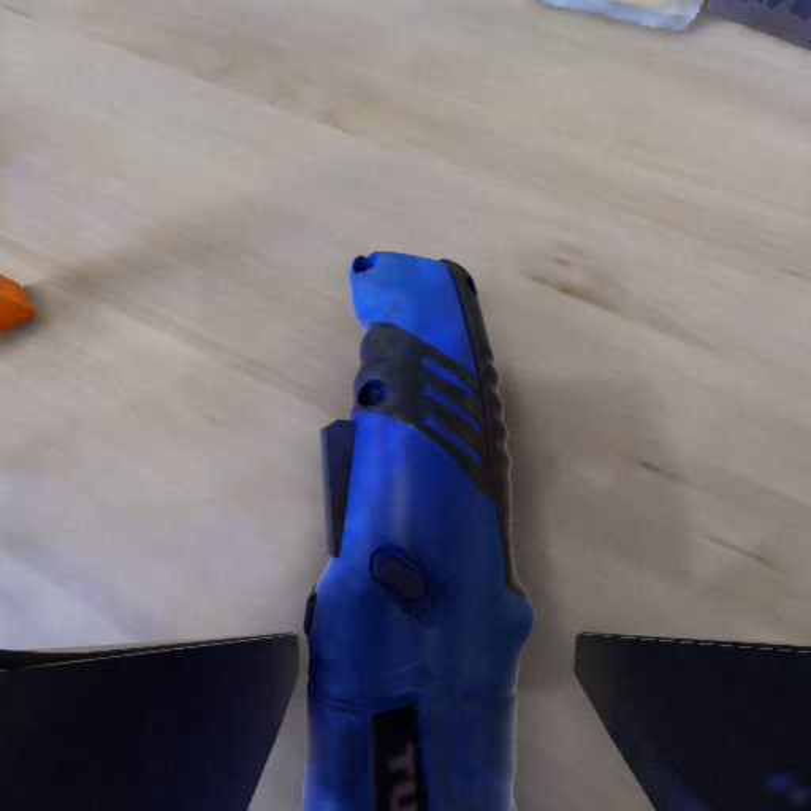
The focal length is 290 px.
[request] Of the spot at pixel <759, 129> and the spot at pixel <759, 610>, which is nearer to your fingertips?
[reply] The spot at pixel <759, 610>.
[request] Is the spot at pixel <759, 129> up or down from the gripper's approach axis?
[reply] Up.
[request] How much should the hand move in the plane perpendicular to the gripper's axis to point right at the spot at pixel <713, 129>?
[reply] 0.159 m right and 0.206 m up.
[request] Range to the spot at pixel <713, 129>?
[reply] Approximately 0.158 m.
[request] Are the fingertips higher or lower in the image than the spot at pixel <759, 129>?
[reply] Lower.
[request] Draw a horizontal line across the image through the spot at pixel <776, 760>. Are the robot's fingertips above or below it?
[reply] Above.
